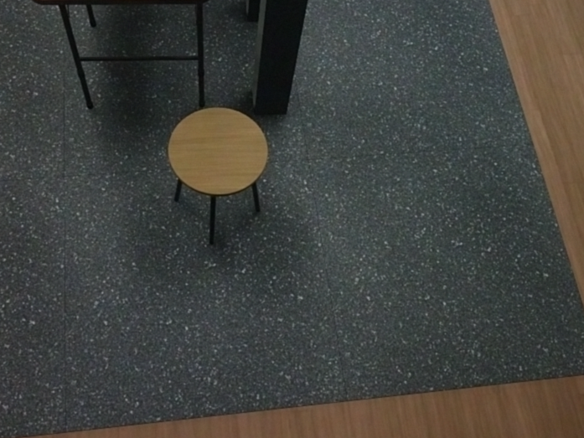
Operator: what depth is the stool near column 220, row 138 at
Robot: approximately 2.27m
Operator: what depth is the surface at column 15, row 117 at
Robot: approximately 2.72m
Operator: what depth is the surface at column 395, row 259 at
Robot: approximately 2.65m
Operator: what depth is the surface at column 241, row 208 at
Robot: approximately 2.66m
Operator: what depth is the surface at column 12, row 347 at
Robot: approximately 2.34m
